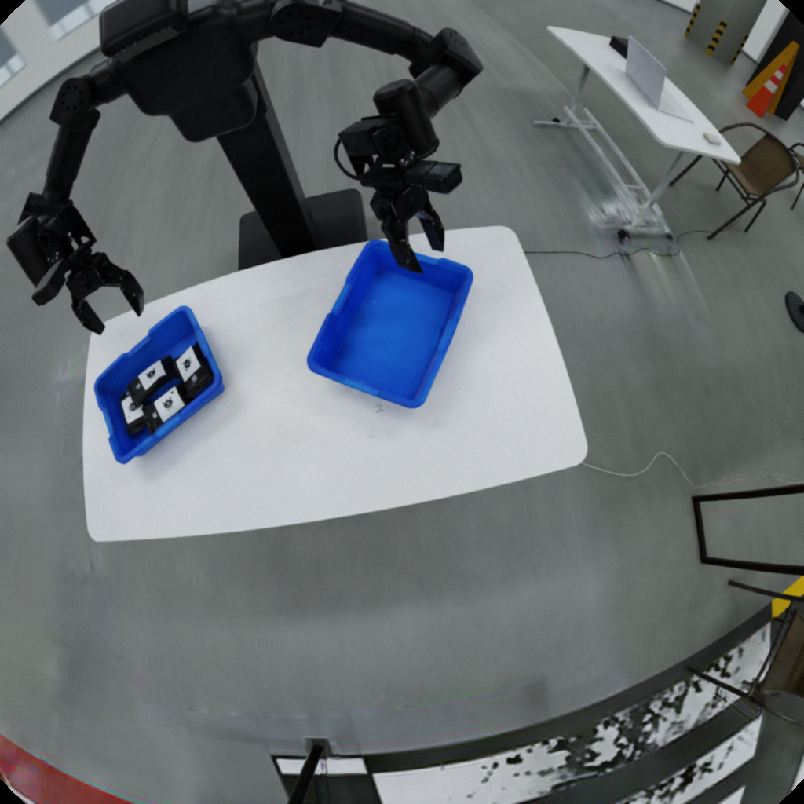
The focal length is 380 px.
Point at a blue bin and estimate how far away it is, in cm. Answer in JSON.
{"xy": [390, 333], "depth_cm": 78.1}
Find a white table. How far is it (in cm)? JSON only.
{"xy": [604, 60], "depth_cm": 118.1}
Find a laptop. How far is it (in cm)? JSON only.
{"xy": [649, 71], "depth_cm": 95.3}
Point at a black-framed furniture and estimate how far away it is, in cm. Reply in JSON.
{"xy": [772, 569], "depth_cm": 83.6}
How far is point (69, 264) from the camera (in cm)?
42.0
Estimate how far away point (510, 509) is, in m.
1.403
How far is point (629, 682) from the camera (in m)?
1.165
